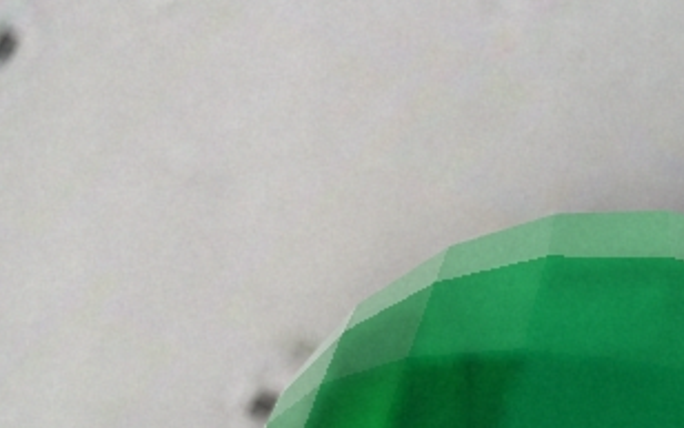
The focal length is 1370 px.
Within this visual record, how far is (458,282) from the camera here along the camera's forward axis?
0.255ft

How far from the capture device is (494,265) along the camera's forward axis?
7.8cm

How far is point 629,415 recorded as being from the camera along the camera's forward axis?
67mm

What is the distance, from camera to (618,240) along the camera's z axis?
0.078 m

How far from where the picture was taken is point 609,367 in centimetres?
6.8

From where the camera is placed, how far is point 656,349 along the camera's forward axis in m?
0.069

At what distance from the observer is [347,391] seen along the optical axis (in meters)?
0.076

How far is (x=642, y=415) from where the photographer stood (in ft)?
0.218
